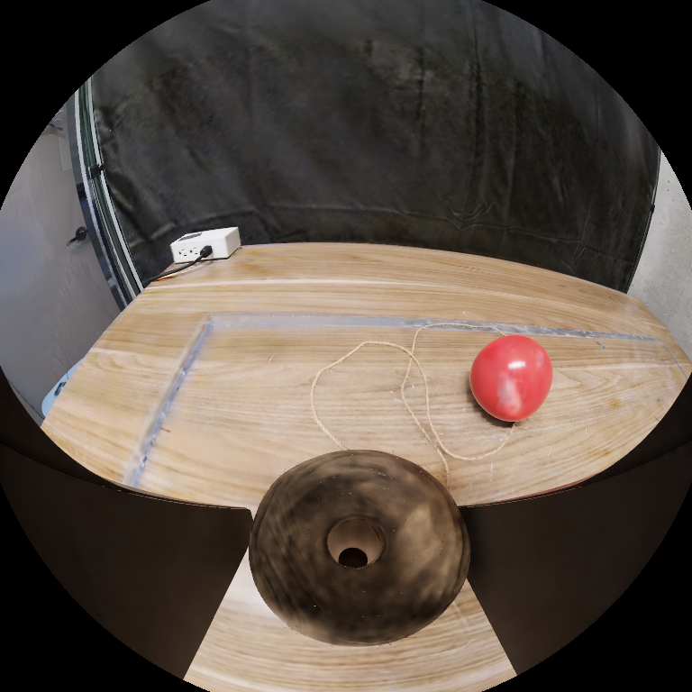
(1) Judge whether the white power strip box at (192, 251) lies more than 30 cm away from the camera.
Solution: yes
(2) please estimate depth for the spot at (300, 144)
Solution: Its depth is about 35.8 cm.
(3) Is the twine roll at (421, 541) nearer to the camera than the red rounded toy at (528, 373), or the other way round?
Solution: It's the twine roll.
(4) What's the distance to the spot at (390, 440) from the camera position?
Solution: It's roughly 19.0 cm from the lens.
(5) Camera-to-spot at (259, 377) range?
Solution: Close to 23.5 cm.
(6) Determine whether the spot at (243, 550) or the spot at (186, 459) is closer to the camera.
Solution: The spot at (243, 550) is in front.
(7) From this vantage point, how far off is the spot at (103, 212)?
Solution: About 33.6 cm.
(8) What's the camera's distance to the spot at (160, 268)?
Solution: I'd estimate 51.9 cm.
